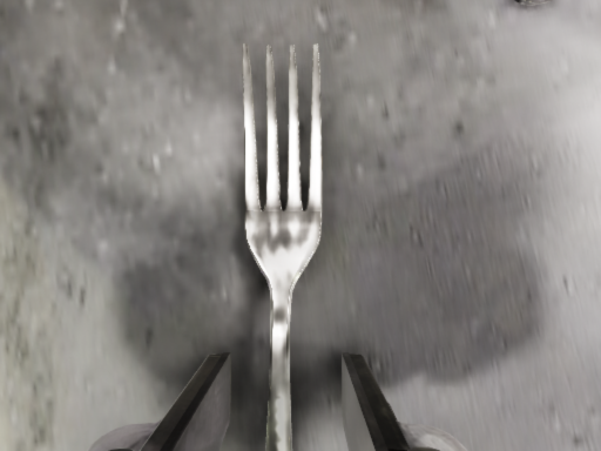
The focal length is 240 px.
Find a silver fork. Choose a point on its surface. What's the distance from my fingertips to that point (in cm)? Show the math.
Where the fingertips would meet: at (285, 381), depth ~ 8.0 cm
Silver fork: at (294, 228), depth ~ 7.9 cm
Ahead = object depth - fingertip depth = 7.9 - 8.0 = -0.1 cm
Right of the fingertips ~ 0.3 cm
Down from the fingertips ~ -5.1 cm
Total distance = sqrt(ahead**2 + right**2 + down**2) = sqrt((-0.1)**2 + 0.3**2 + (-5.1)**2) = 5.1 cm
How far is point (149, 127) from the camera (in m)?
0.083
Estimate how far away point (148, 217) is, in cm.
8.2
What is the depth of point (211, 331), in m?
0.080
